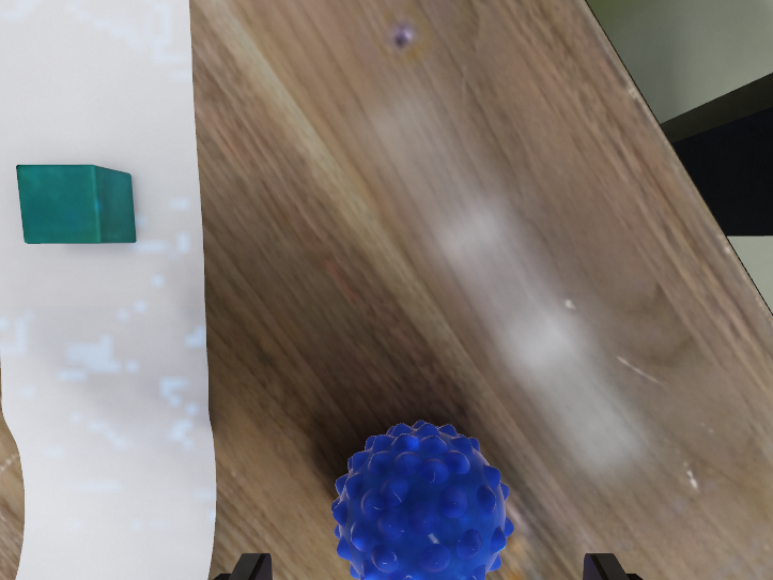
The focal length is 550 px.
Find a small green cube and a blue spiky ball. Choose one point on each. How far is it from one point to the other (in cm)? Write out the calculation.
Small green cube: pixel (65, 188), depth ≈ 18.4 cm
Blue spiky ball: pixel (391, 530), depth ≈ 16.9 cm
Difference across the image ≈ 15.3 cm
Depth difference = 18.4 − 16.9 = 1.5 cm
Straight-line distance = √(difference across the image² + depth difference²) = √(15.3² + 1.5²) = 15.4 cm
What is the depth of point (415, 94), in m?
0.207
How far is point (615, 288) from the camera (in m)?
0.219
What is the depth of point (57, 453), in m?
0.226
